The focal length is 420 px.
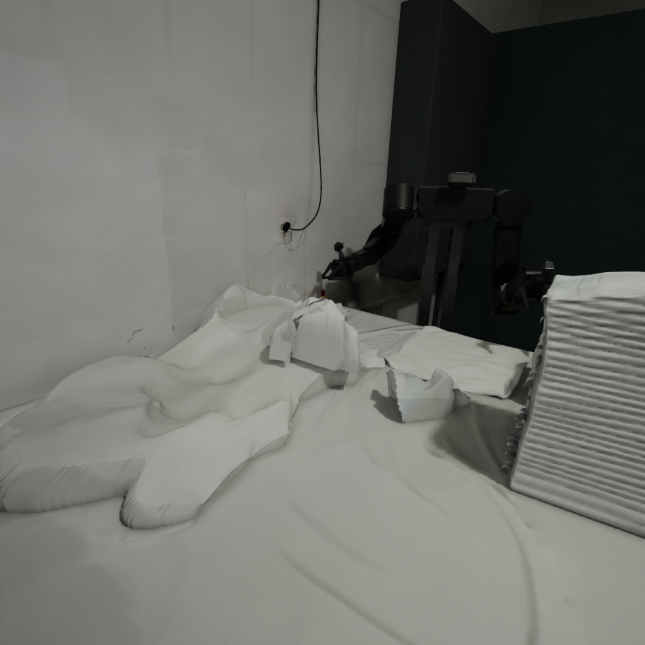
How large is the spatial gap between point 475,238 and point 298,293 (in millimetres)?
1425

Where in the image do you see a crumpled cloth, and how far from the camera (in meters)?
[437, 402], 0.974 meters

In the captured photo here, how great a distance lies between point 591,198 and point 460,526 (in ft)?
7.023

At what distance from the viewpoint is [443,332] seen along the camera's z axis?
1539 mm

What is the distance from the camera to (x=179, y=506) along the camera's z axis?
672 millimetres

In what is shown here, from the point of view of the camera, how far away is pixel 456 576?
605mm

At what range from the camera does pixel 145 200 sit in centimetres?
113.5

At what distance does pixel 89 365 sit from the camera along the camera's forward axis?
1.001 meters

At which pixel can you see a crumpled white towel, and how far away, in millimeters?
[318,348], 1028 millimeters

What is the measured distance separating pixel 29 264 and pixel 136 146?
0.393 metres

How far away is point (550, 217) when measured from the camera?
2.327 metres

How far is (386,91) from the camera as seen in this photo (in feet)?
6.169

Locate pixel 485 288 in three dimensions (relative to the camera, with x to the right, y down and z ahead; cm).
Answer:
(102.2, -21.5, 264.3)

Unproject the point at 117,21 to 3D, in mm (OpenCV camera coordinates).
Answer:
(-479, -702, 984)

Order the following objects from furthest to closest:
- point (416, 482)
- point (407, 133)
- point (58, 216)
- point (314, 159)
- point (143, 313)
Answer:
point (407, 133)
point (314, 159)
point (143, 313)
point (58, 216)
point (416, 482)

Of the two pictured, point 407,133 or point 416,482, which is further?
point 407,133

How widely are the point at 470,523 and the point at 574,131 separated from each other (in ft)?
7.334

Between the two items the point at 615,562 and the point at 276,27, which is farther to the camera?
the point at 276,27

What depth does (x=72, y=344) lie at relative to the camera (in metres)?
1.074
